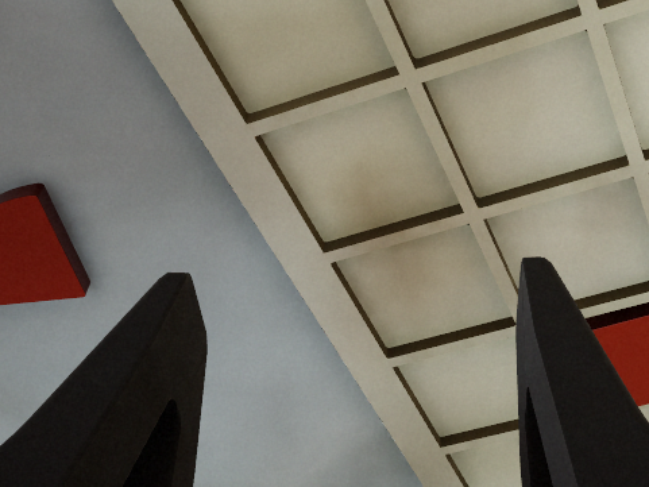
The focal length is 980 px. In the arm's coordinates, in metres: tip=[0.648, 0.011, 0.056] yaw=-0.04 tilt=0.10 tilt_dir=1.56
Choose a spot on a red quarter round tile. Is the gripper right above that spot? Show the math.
Red quarter round tile: at (15, 231)
Spot straight below the gripper: (377, 95)
Gap right in the picture: about -0.066 m
Gap up in the picture: about -0.029 m
Picture right, in the arm's axes = (cos(yaw), sin(yaw)) = (cos(-0.04), sin(-0.04)) = (0.999, -0.040)
Picture up, in the arm's axes = (-sin(yaw), cos(yaw)) = (0.040, 0.999)
Move = gap right * picture right + gap up * picture up = -0.066 * (0.999, -0.040) + (-0.029) * (0.040, 0.999) = (-0.067, -0.026) m
New position = tip + move = (0.648, 0.011) + (-0.067, -0.026) = (0.581, -0.015) m
Distance to move = sqrt((-0.067)^2 + (-0.026)^2) = 0.072 m
Lined up (within 0.02 m)? 0.072 >= 0.02, so no
